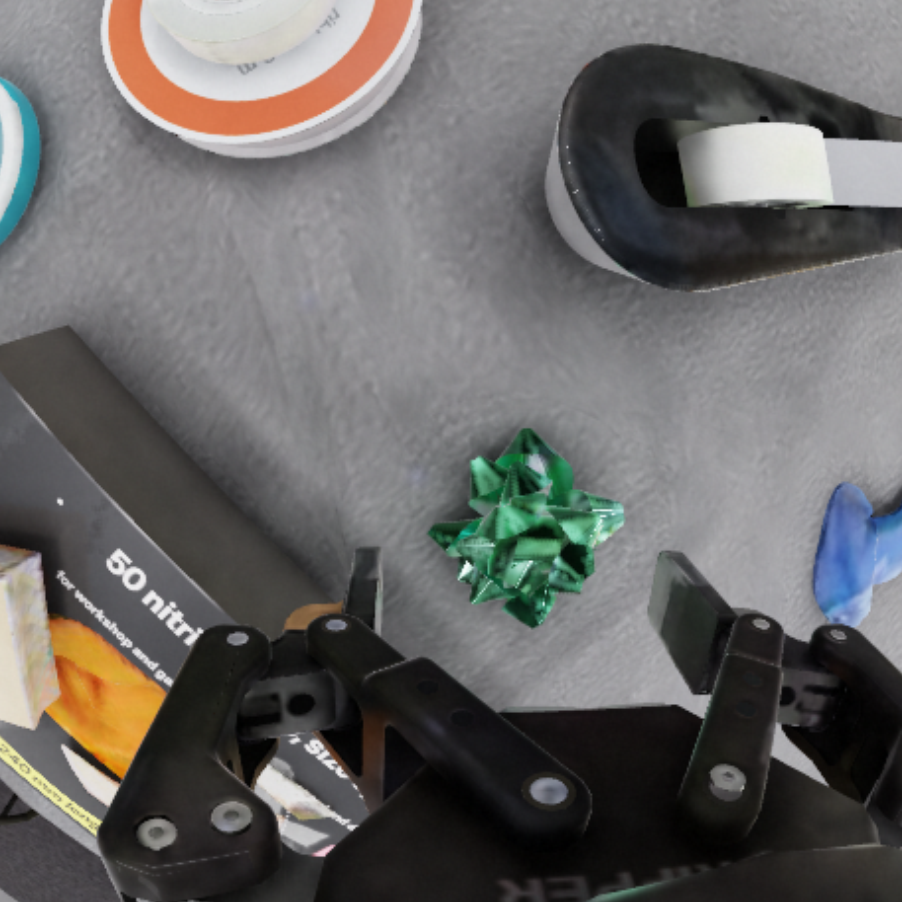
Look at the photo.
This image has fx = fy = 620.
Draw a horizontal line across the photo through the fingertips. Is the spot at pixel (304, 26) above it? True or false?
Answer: True.
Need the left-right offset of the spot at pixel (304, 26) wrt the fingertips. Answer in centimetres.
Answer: Left 6 cm.
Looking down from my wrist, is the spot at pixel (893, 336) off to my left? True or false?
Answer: False.
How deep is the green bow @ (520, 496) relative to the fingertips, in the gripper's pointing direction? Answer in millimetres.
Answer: 22 mm.
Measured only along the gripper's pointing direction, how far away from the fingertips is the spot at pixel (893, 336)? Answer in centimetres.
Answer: 5 cm.
